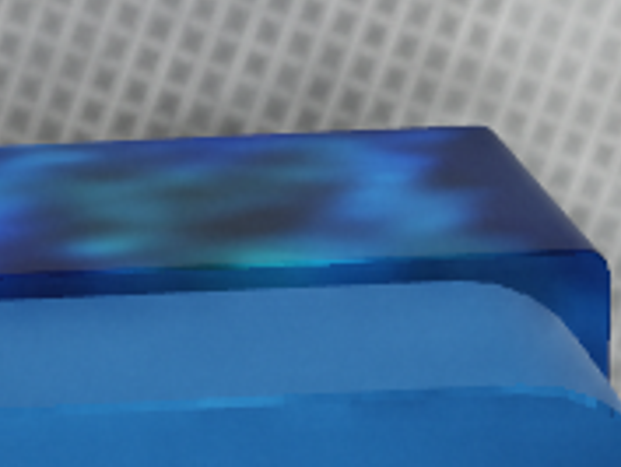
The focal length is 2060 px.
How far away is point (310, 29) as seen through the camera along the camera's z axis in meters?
0.166

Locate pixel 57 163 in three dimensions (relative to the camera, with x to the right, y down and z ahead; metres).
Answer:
(-0.019, -0.005, 0.152)

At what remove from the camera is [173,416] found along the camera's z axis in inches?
4.16

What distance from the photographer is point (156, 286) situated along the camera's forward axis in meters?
0.124

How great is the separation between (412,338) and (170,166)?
0.130 feet

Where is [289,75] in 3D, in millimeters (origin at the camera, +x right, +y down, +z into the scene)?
(-2, -13, 166)

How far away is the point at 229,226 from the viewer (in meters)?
0.133

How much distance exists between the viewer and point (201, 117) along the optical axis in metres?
0.166

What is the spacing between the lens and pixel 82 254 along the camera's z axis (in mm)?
127

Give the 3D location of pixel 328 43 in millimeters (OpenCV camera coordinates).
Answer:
(1, -15, 166)

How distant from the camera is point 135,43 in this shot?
16.4 centimetres

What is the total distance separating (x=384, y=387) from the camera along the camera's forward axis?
0.352ft

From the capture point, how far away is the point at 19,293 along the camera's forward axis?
0.123 metres
